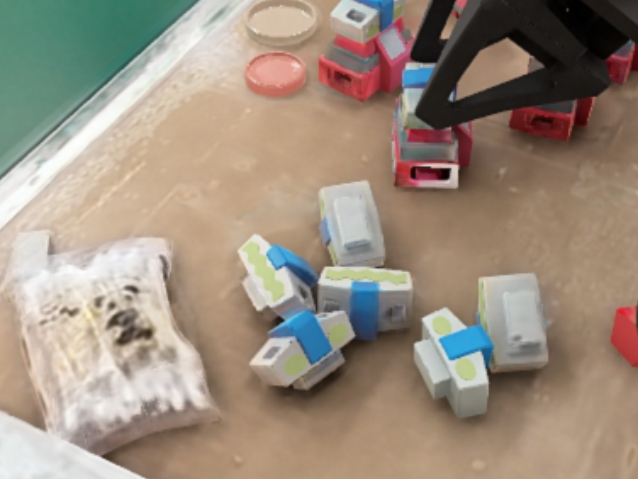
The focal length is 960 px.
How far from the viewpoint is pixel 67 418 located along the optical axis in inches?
13.67

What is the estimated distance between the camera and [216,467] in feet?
1.141

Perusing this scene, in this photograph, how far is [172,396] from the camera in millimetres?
355

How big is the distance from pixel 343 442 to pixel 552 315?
4.14 inches

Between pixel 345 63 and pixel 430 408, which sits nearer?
pixel 430 408

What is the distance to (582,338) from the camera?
38.6 centimetres

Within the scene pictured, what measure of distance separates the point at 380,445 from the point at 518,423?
0.052 meters

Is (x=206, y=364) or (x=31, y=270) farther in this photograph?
(x=31, y=270)

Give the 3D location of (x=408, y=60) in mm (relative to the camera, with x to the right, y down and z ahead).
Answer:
(46, -93, 494)

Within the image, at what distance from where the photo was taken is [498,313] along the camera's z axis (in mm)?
368

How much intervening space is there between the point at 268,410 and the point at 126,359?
2.24 inches

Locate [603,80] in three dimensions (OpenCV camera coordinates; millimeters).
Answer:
(112, -63, 377)

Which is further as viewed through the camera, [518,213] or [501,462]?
[518,213]

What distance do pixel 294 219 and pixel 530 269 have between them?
10.6 centimetres

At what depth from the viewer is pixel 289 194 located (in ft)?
1.461

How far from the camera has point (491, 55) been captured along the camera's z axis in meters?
0.519

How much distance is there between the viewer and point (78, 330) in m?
0.368
